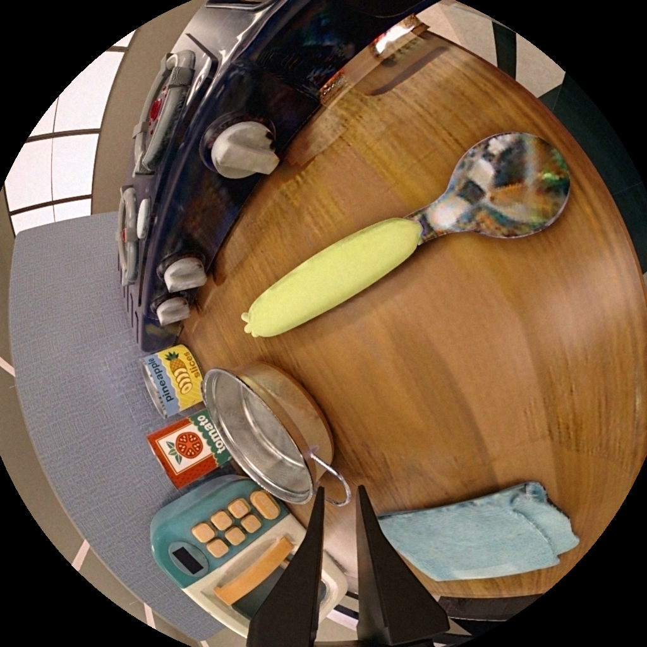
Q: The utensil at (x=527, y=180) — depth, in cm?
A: 4.2cm.
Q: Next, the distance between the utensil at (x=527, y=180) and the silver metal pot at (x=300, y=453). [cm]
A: 13.3cm.
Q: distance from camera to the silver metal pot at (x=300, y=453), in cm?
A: 9.7cm.
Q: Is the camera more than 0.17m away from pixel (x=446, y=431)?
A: No.
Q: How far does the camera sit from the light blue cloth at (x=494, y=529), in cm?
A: 6.8cm.
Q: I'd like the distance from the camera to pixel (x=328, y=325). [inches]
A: 4.3in.
